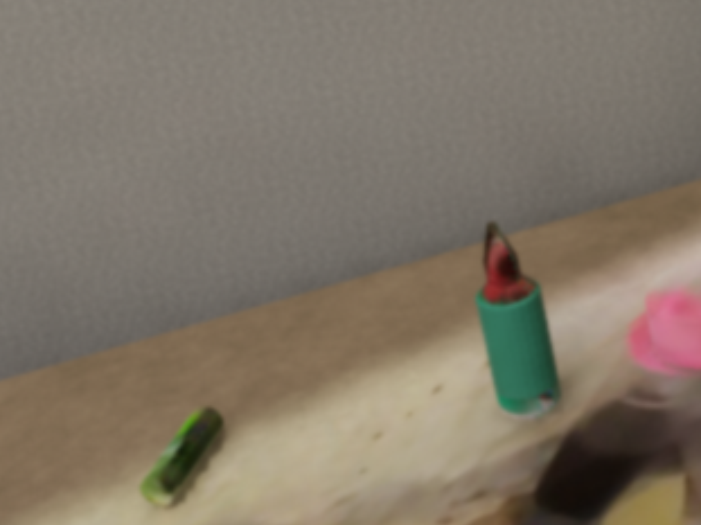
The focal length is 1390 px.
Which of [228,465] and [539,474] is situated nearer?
[539,474]

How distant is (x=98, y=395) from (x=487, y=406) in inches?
12.90

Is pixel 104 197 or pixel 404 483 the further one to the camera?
pixel 104 197

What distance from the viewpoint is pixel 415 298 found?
43.36 inches

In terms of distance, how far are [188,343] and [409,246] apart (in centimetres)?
21.3

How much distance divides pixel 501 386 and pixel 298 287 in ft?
1.127

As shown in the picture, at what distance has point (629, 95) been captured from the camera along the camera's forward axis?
1175 mm

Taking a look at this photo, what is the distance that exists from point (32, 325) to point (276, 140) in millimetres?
263

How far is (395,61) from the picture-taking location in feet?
3.734

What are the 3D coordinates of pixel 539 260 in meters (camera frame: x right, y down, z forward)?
(0.151, -0.002, 1.105)

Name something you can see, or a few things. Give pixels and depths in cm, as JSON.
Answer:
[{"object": "small green cylinder", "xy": [163, 478], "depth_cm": 92.3}, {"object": "green glue bottle", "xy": [524, 325], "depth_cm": 87.7}]

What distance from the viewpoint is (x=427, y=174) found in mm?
1183

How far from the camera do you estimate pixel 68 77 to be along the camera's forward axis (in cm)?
111.2

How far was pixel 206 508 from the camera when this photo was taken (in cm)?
91.8

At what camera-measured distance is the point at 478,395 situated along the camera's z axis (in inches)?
37.54

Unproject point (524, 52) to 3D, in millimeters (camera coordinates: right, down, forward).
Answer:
(144, -174, 1148)

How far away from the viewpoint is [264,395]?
1.028 meters

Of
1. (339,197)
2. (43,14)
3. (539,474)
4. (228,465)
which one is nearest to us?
(539,474)
